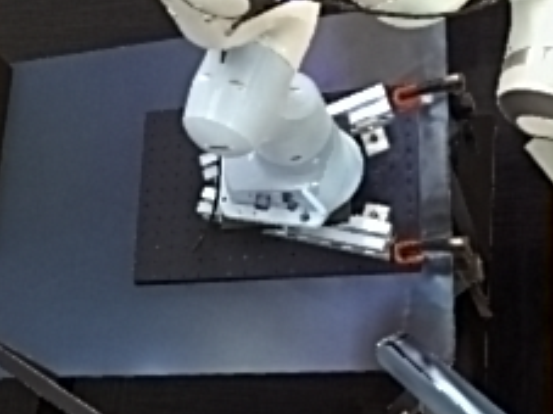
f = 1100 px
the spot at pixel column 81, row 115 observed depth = 1.90 m
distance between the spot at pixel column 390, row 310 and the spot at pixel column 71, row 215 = 0.57 m
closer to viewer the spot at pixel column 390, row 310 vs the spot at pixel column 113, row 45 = the spot at pixel column 390, row 310
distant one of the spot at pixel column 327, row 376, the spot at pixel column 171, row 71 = the spot at pixel column 327, row 376
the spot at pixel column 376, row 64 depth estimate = 1.77 m
